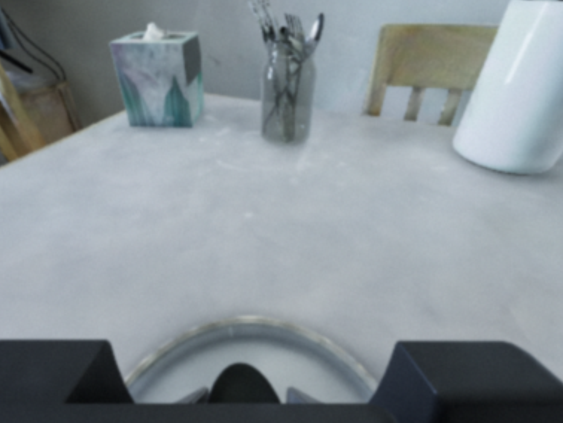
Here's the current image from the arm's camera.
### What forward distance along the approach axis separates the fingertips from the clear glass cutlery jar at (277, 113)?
0.334 m

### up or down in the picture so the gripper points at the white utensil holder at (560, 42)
up

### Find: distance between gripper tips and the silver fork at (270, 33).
0.416 m

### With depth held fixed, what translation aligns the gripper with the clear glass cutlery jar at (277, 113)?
right 0.044 m and up 0.118 m

